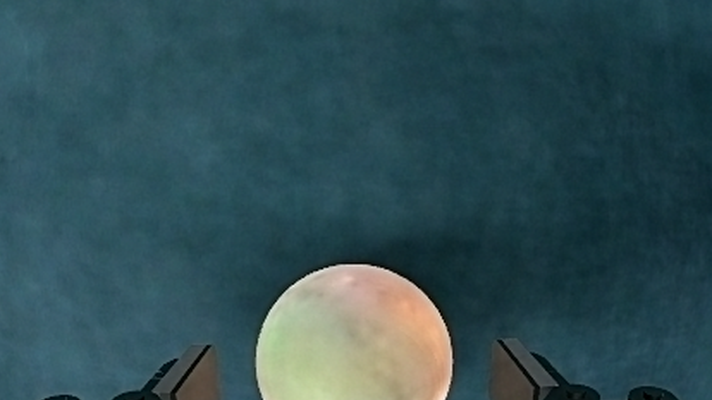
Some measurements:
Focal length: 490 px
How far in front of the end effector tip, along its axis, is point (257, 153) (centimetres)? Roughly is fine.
Point (257, 153) is 4 cm ahead.

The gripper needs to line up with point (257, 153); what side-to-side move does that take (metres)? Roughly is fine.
Something like 0.04 m left.

